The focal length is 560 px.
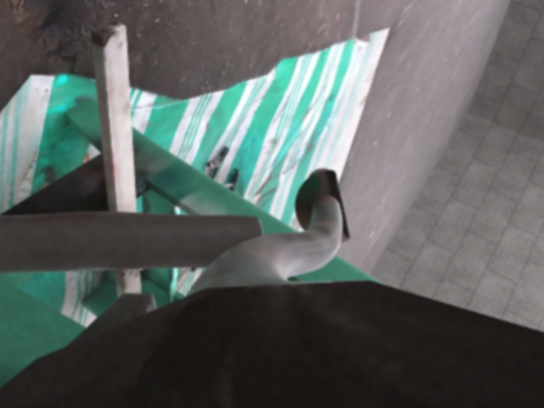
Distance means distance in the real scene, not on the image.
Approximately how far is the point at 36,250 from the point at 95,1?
420 millimetres

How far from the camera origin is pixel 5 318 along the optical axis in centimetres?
41.1

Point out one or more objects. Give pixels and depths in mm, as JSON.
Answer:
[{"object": "long wooden strip", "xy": [116, 108], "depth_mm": 449}]

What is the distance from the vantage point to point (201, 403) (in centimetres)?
10.2

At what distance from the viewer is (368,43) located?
4.707 feet

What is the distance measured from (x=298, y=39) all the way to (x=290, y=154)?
349 mm

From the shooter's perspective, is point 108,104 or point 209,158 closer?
point 108,104

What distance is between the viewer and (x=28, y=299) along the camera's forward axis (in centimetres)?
42.8

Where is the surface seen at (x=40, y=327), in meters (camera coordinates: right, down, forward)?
(-0.171, 0.091, 0.414)

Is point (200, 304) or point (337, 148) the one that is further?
point (337, 148)

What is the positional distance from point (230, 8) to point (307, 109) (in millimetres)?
472

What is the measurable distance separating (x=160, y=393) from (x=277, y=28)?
92.3cm

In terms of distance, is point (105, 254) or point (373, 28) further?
point (373, 28)

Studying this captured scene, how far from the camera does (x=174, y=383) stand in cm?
9.8

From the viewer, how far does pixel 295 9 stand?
3.200 ft

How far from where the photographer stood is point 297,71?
1.09 metres

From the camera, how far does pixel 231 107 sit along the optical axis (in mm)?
938

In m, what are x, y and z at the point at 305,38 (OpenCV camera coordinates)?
(0.063, -0.312, 1.059)
